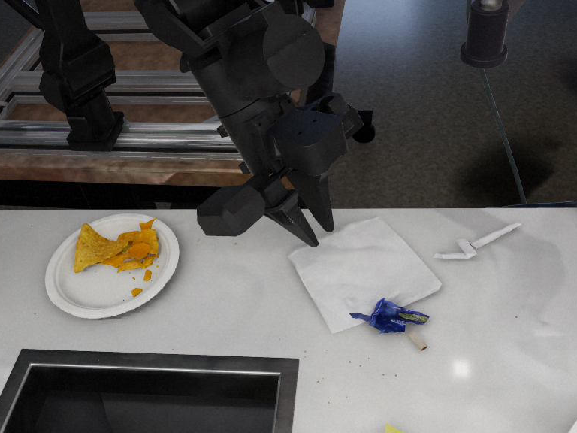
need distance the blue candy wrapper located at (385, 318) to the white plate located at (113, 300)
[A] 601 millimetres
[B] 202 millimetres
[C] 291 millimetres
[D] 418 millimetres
[C]
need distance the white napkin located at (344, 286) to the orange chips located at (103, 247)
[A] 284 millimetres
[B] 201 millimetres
[A]
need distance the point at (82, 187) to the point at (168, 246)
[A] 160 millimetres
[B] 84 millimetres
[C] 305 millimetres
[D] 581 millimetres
[C]
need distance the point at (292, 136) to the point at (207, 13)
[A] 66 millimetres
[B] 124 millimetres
[B]
